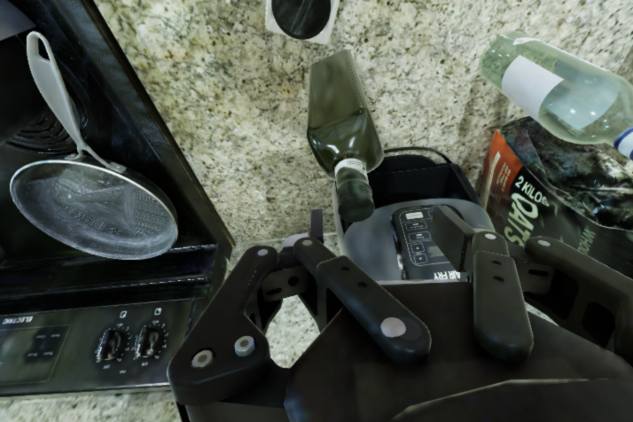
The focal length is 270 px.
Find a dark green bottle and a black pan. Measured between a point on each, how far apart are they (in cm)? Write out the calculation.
Dark green bottle: at (359, 152), depth ≈ 27.1 cm
Black pan: at (105, 224), depth ≈ 59.4 cm
Offset in the image plane ≈ 52.1 cm
Depth offset = 59.4 − 27.1 = 32.3 cm
Distance = √(offset in the image plane² + depth offset²) = √(52.1² + 32.3²) = 61.3 cm
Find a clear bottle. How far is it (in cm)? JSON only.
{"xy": [549, 71], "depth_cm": 32.1}
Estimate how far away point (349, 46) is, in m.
0.427
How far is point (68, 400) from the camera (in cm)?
53.5
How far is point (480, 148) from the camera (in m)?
0.563
